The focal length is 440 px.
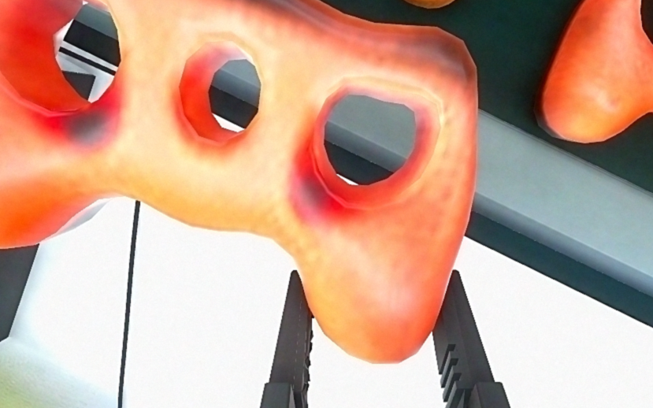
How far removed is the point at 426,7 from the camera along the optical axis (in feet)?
0.670

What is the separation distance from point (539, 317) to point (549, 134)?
0.097 meters

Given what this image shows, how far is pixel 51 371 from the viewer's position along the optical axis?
0.921 feet

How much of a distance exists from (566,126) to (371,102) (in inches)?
3.47

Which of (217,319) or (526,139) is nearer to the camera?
(526,139)

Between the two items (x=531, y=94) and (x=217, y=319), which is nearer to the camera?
(x=531, y=94)

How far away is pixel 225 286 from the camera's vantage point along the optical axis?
25.1 cm

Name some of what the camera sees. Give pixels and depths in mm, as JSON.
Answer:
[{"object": "thin black cord", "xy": [120, 391], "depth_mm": 273}]

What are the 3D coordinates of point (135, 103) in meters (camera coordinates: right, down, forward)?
(-0.046, -0.024, 0.110)

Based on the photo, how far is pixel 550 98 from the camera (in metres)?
0.186

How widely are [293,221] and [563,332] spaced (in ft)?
0.624

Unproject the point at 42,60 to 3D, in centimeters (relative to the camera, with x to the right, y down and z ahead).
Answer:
(-7.4, -3.7, 12.3)

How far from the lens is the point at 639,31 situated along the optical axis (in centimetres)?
17.1

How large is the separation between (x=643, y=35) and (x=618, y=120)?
1.31 inches

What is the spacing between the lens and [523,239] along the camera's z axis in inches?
8.88

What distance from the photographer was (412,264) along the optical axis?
103 mm

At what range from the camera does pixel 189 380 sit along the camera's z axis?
267 mm

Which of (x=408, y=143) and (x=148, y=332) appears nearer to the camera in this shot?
(x=408, y=143)
